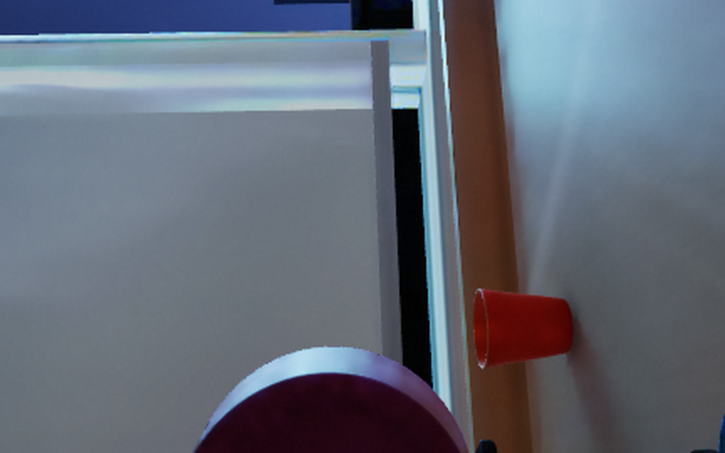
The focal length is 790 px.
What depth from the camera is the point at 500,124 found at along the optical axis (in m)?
1.040

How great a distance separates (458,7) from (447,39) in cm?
5.2

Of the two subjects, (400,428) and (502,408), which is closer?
(400,428)

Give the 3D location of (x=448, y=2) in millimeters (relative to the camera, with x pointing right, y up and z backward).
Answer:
(119, 308, -1090)

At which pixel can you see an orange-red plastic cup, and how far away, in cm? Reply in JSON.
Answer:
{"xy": [549, 322], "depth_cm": 73.5}

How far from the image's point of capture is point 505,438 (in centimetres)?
92.7

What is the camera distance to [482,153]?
102.8 cm

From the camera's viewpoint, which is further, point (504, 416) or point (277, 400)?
point (504, 416)

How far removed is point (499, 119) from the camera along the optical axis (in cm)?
104.2

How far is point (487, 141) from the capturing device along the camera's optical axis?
103.3 cm

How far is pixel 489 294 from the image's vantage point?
747 mm

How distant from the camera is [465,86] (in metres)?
1.054

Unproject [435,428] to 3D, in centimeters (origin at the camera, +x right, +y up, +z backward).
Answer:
(1.3, -3.5, -13.7)

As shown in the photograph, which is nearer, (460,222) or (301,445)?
(301,445)

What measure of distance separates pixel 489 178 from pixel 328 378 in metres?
0.900

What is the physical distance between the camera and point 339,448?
136 mm

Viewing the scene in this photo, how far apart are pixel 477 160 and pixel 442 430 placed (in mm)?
906

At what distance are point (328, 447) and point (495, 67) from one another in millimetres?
978
